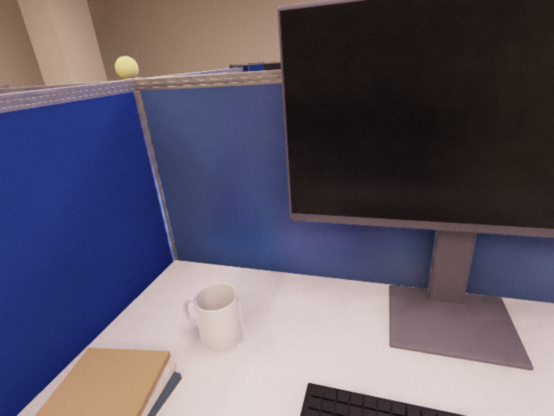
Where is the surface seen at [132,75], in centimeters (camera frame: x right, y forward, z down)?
(-31.4, 72.9, -28.7)

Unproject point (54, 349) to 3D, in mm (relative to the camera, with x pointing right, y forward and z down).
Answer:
(-383, 578, 244)

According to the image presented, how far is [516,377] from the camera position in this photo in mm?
518

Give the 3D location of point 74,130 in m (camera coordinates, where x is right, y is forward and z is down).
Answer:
(-0.357, 0.592, -0.137)

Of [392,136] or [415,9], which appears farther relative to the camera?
[392,136]

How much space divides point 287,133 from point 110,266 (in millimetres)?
454

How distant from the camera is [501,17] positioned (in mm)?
421

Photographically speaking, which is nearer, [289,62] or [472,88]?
[472,88]

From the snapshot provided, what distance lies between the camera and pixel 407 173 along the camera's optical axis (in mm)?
532

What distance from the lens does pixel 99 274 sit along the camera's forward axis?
662 millimetres

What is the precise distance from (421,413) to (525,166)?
14.77 inches

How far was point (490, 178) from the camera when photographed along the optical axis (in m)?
0.500

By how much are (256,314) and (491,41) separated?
1.956 feet

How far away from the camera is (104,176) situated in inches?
26.02

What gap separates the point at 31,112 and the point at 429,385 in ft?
2.445

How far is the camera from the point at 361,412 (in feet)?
1.513

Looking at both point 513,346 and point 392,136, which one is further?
point 513,346

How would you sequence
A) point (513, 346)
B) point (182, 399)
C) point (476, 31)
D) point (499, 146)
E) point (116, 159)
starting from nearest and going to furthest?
1. point (476, 31)
2. point (499, 146)
3. point (182, 399)
4. point (513, 346)
5. point (116, 159)

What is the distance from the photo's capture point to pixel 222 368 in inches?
22.52

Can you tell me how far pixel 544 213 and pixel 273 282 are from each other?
52.4cm

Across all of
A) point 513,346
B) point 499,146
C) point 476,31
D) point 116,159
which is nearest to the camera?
point 476,31

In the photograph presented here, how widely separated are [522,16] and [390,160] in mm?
235

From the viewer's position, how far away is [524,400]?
1.587ft
